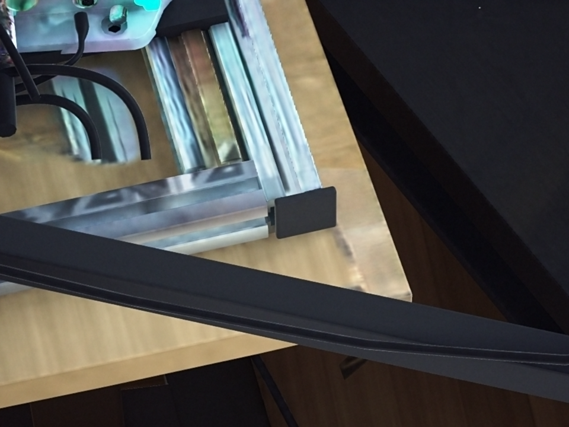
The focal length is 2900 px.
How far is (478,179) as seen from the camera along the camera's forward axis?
2.136m

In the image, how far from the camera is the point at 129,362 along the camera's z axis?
1730mm

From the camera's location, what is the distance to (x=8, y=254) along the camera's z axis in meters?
1.327

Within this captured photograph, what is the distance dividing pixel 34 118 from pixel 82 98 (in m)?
0.034

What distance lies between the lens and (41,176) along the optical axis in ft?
5.914

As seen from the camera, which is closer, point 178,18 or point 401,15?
point 178,18

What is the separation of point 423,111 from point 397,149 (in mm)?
262

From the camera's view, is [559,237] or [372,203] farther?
[559,237]

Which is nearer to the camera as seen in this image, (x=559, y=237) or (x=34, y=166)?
(x=34, y=166)

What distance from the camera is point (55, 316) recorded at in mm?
1743

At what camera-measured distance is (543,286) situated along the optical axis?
2.111 metres

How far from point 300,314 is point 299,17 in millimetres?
595

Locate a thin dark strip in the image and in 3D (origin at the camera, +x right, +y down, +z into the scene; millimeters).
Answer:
[280,398], at (-3, 163, 2549)

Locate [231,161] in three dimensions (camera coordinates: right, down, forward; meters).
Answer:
(-0.032, -0.032, 1.765)

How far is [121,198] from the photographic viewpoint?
5.735ft

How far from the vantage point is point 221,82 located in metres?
1.827

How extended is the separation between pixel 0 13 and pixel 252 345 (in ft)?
0.835

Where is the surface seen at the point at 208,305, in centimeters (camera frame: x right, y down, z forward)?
(-3.4, 4.2, 131.4)
